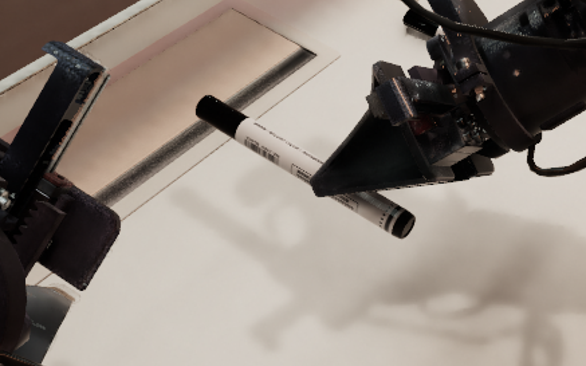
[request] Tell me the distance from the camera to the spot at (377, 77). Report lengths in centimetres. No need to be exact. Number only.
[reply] 36
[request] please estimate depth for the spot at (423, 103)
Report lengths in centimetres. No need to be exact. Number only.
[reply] 35
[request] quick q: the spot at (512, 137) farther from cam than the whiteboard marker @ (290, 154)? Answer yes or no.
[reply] No.
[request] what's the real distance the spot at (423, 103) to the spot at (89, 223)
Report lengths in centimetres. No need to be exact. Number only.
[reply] 15
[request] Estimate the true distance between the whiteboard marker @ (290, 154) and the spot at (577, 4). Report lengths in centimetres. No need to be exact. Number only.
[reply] 17
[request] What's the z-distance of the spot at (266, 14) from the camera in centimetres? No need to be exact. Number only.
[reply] 66
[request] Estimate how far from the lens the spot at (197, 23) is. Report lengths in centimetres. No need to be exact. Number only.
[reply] 65
